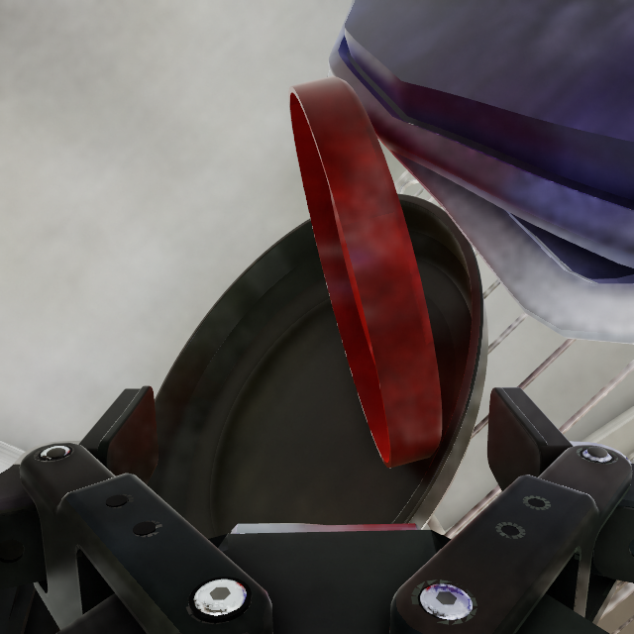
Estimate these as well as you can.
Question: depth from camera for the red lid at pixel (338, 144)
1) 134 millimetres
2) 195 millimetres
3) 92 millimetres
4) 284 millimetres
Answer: 2) 195 millimetres

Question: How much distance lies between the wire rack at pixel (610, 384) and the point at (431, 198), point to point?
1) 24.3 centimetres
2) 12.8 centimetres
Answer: 1) 24.3 centimetres

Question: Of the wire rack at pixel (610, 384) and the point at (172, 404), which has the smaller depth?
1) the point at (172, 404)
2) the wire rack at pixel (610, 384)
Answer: 2) the wire rack at pixel (610, 384)

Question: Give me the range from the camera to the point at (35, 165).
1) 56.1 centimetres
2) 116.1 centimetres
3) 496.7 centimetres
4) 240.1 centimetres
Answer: 1) 56.1 centimetres

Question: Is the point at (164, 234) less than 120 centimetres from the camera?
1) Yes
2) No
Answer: 1) Yes

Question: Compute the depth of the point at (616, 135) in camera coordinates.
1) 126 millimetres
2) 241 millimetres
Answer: 1) 126 millimetres

